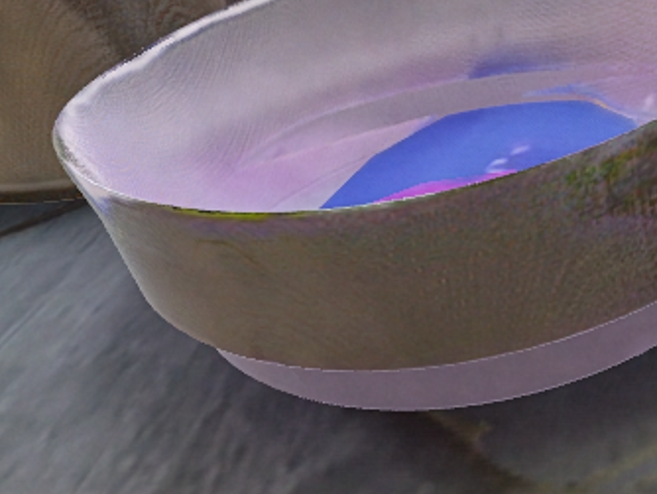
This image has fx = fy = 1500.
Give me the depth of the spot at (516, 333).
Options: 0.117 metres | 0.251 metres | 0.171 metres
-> 0.171 metres
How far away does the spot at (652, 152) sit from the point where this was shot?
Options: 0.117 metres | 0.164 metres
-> 0.164 metres
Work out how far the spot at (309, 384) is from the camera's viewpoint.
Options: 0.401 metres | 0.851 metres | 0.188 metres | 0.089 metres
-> 0.188 metres
